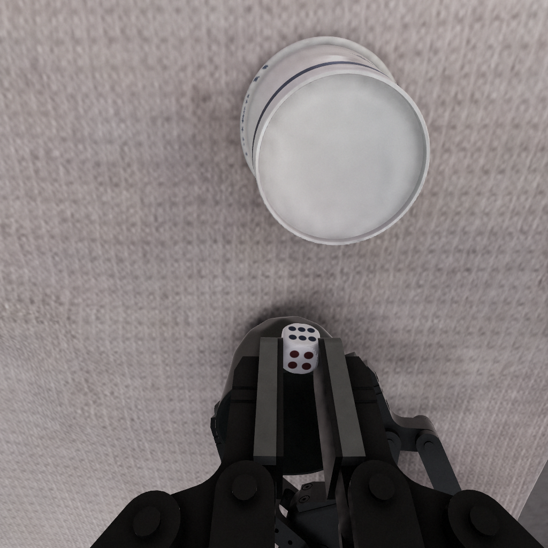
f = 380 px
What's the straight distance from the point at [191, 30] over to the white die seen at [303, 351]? 156 mm
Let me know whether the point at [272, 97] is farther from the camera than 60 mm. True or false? true
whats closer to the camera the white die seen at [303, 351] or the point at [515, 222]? the white die seen at [303, 351]
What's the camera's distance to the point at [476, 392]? 266 mm
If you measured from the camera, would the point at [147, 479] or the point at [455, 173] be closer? the point at [455, 173]
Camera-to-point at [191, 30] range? 175 mm
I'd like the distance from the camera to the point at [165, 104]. 188 mm
